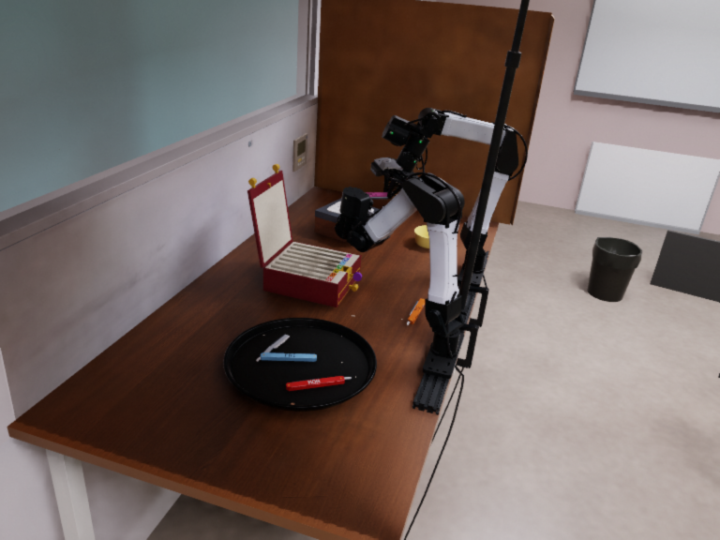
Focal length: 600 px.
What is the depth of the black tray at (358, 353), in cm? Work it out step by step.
Actual span ≈ 36.3 cm
Opposite edges: (223, 364), (376, 364)
Span in pixels = 376 − 223 = 153 px
Distance from the camera = focal length × actual span ÷ span in pixels = 600 × 36.3 ÷ 153 = 142.4 cm
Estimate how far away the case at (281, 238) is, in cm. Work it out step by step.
Actual span ≈ 37.3 cm
Opposite edges: (249, 203), (340, 302)
Span in pixels = √((340 − 249)² + (302 − 203)²) = 134 px
Distance from the camera = focal length × actual span ÷ span in pixels = 600 × 37.3 ÷ 134 = 167.0 cm
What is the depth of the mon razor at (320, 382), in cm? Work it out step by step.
Actual span ≈ 15.5 cm
Opposite edges: (285, 387), (351, 378)
Span in pixels = √((351 − 285)² + (387 − 378)²) = 67 px
Distance from the camera = focal length × actual span ÷ span in pixels = 600 × 15.5 ÷ 67 = 138.8 cm
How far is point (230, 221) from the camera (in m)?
1.932
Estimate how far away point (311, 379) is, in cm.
139.9
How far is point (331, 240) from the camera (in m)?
2.120
